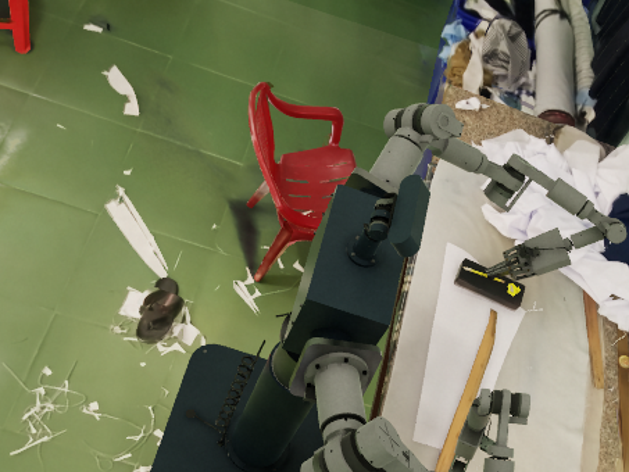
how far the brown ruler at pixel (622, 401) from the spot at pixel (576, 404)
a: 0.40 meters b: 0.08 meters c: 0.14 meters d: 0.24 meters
c
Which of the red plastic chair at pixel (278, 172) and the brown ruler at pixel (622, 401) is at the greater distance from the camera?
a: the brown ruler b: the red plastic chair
b
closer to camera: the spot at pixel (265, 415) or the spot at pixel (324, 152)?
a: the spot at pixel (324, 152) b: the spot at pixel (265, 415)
b
